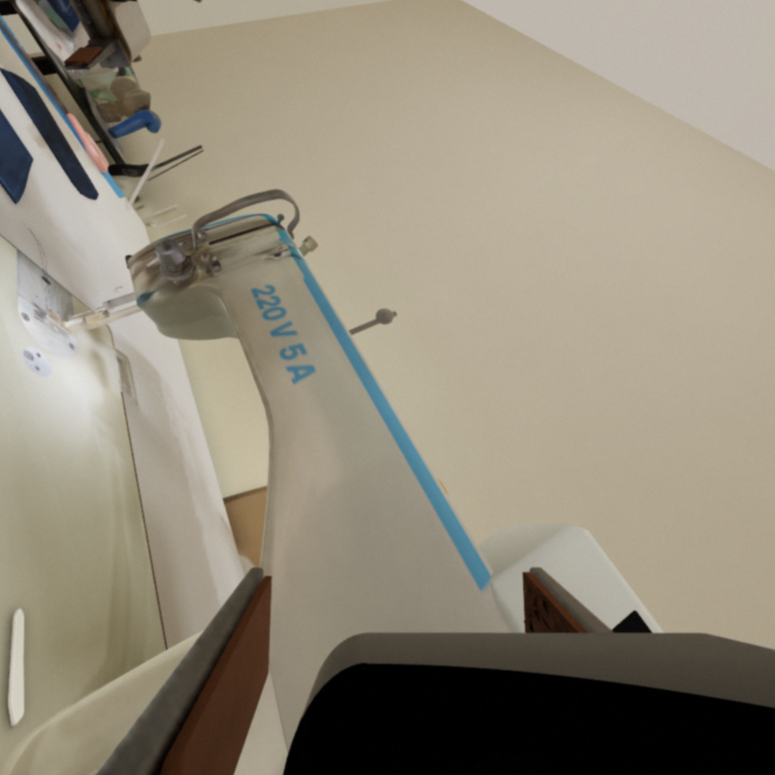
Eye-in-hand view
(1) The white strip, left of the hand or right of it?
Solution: Left
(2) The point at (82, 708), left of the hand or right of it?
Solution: Left
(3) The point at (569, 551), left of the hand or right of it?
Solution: Right
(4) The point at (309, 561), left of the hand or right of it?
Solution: Left
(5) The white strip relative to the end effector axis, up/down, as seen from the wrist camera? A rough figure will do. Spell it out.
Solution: Down: five centimetres
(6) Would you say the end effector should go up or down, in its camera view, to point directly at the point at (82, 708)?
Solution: Down
